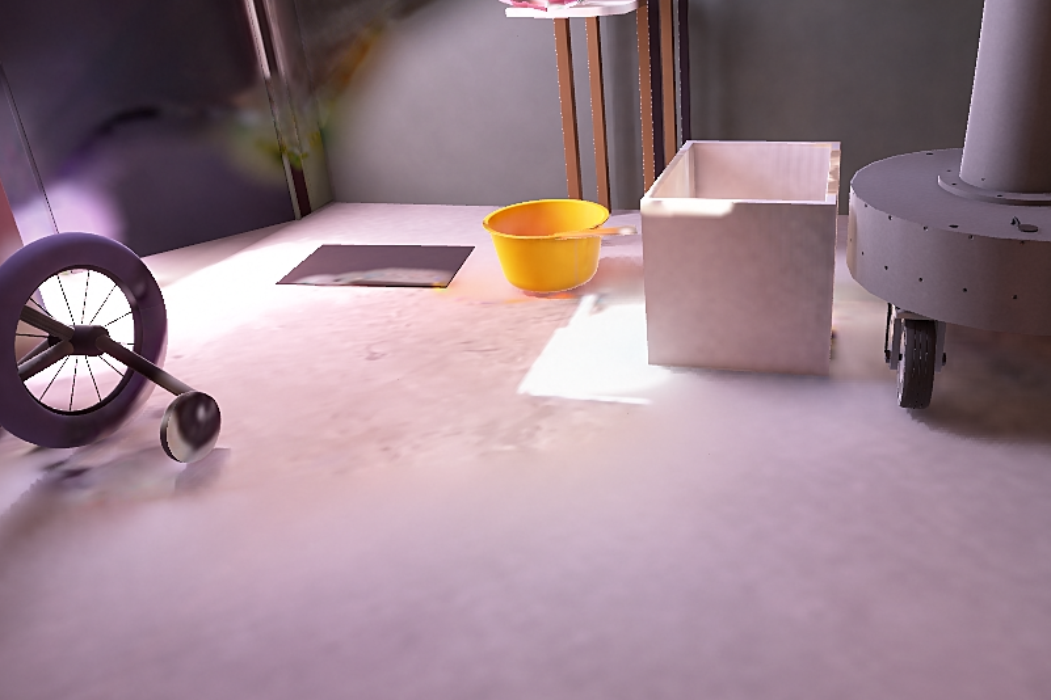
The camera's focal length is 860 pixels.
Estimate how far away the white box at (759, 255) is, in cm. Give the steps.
True size ≈ 33.1 cm
Opposite edges: (643, 250), (835, 259)
Apparent size = √((835 − 643)² + (259 − 250)²) = 192 px
Distance = focal length × true size ÷ apparent size = 860 × 33.1 ÷ 192 = 148.3 cm
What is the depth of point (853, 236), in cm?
142.6
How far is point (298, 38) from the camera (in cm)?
248.8
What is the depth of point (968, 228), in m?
1.22
